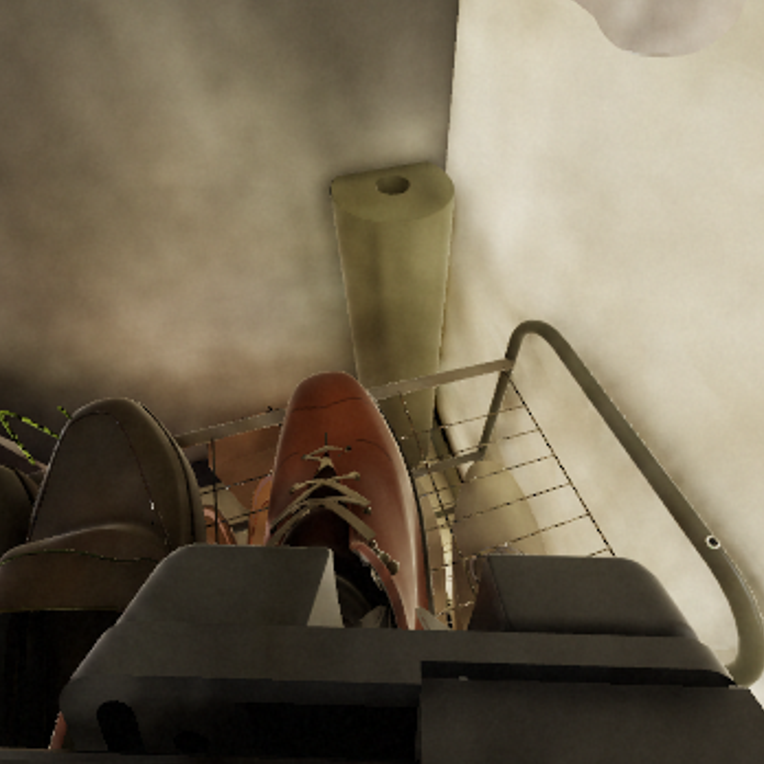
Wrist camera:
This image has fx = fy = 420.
> How far should I advance the hand so its fingertips are level with the shoe rack at 743,604 (millimeters)? Reply in plain English.
The forward distance from the fingertips along the tool axis to the shoe rack at 743,604 is 61 mm.
> What is the distance that the fingertips are from the rolled mat at 398,211 (millimeters)? Reply in plain English.
Distance from the fingertips to the rolled mat at 398,211: 395 mm.
> Is the shoe rack at 743,604 located at the right of the gripper, in this picture?
yep
